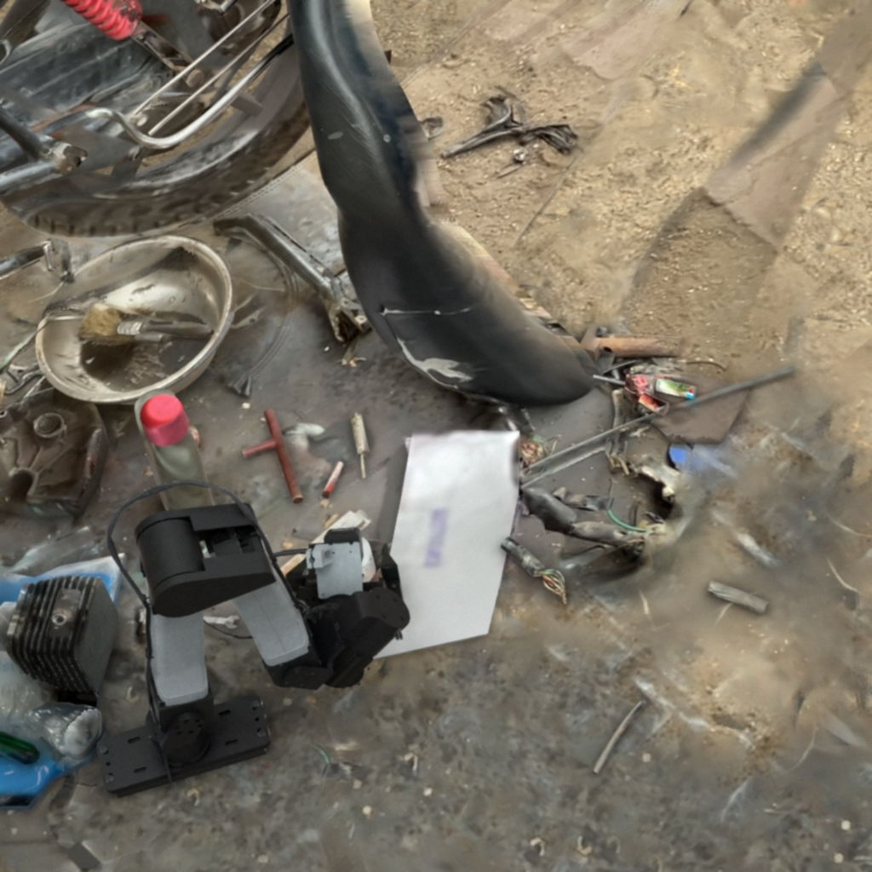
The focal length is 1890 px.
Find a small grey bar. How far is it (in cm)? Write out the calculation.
Position in the image: (753, 603)
Edges: (708, 586), (767, 608)
Span in the image = √((767 − 708)² + (608 − 586)²) = 63 px
Physical span ≈ 7.4 cm
Distance from the camera = focal length × physical span / span in the image = 1890 × 7.4 / 63 = 222.0 cm
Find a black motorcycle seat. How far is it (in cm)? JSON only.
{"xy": [503, 356], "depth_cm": 242.0}
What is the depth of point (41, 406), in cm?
249.1
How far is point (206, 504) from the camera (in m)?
2.337
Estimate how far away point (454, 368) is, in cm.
242.0
